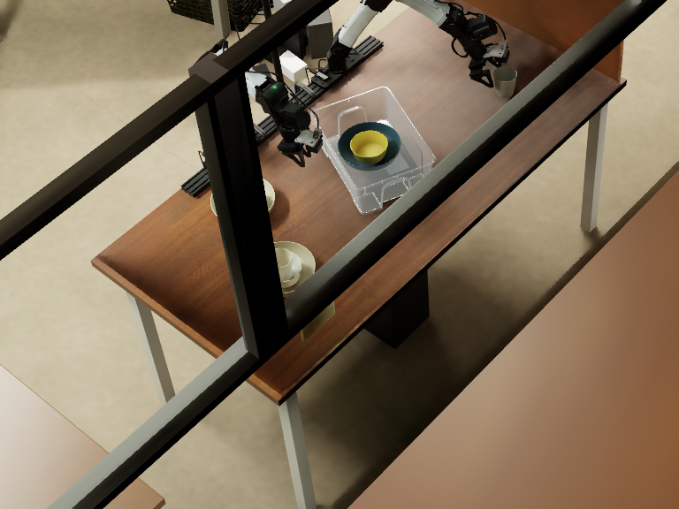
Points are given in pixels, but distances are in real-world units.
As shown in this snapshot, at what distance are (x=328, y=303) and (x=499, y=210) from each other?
176.8cm

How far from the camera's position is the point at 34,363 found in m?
5.057

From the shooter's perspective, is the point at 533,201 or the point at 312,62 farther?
the point at 312,62

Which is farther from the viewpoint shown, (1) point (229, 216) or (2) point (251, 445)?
(2) point (251, 445)

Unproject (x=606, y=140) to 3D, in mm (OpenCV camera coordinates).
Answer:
(1038, -441, 5538)

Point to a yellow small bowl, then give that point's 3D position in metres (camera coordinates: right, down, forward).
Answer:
(372,146), at (0.106, -0.346, 4.561)

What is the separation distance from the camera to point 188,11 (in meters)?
6.159

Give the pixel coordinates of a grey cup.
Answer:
[502,86]

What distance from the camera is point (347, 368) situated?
16.213 ft

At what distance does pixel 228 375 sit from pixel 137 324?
1053mm

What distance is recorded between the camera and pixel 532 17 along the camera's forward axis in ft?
15.738

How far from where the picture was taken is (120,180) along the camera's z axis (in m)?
5.599

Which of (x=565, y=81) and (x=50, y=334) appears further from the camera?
(x=50, y=334)

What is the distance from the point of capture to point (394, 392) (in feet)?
15.948

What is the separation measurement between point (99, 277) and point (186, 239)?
100.0 centimetres

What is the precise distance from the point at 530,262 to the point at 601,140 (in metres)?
0.544

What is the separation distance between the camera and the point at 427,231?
14.236 feet

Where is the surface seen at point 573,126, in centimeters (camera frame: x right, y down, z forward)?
(74.9, -40.9, 457.4)

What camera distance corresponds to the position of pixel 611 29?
428.1 centimetres
